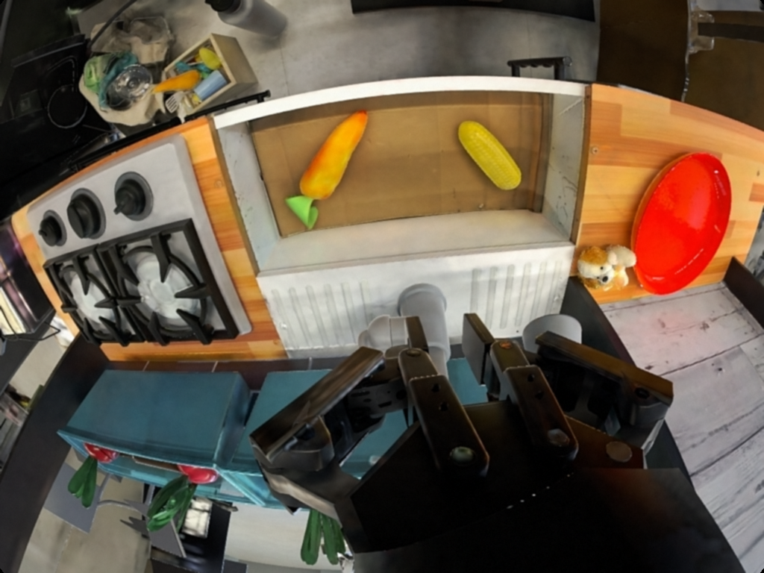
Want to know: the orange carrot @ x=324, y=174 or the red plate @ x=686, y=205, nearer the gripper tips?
The orange carrot.
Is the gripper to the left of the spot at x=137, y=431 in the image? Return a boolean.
False
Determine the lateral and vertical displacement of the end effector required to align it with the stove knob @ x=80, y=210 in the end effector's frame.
Left 33.1 centimeters / up 8.0 centimeters.
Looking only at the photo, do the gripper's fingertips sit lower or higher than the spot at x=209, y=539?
Higher.
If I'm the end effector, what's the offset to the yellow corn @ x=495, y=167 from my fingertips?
Right 8.7 centimeters / up 10.0 centimeters / forward 17.9 centimeters.
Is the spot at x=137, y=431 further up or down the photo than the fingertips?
Down.
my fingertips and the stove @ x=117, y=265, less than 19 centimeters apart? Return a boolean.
False
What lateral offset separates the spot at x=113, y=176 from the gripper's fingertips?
Left 28.4 centimeters.
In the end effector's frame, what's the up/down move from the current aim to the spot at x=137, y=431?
Down 14.2 centimeters.
